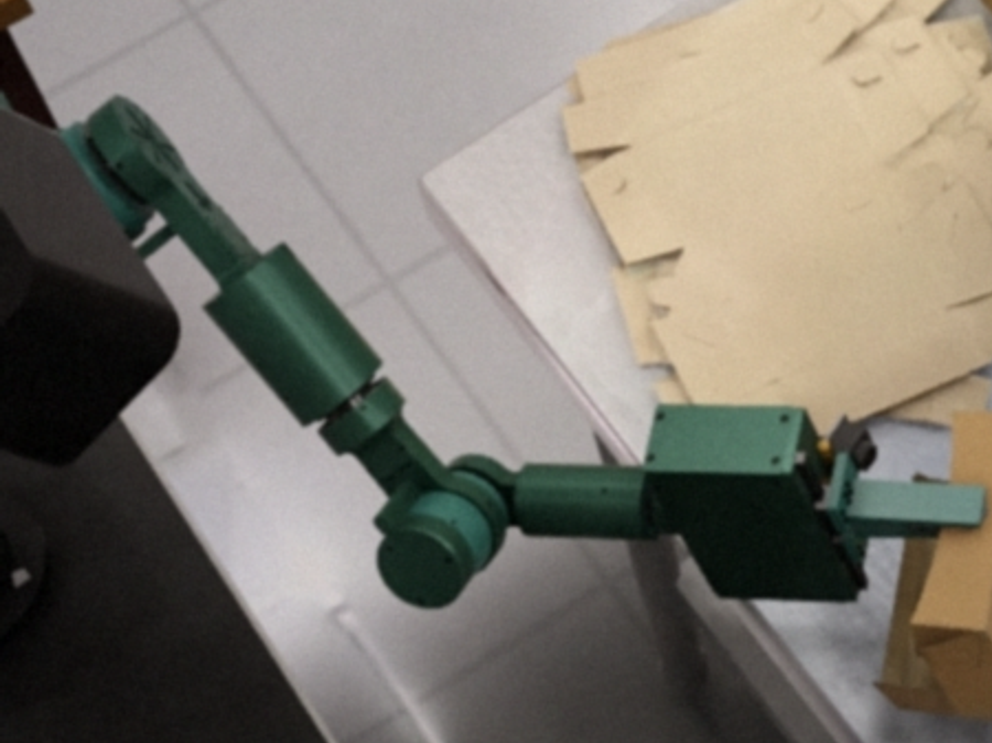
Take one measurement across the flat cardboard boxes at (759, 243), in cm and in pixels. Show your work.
Real size ≈ 18.8 cm
Opposite edges: (650, 297), (905, 172)
Apparent size = sqrt((905 - 650)^2 + (297 - 172)^2) = 284 px
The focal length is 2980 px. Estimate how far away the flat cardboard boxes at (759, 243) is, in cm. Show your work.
Distance from the camera = focal length * real size / apparent size = 2980 * 18.8 / 284 = 197.3 cm
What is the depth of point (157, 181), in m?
1.632
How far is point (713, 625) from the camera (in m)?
2.448
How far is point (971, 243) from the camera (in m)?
1.924
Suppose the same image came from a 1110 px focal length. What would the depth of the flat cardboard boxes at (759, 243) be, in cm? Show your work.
Distance from the camera = focal length * real size / apparent size = 1110 * 18.8 / 284 = 73.5 cm
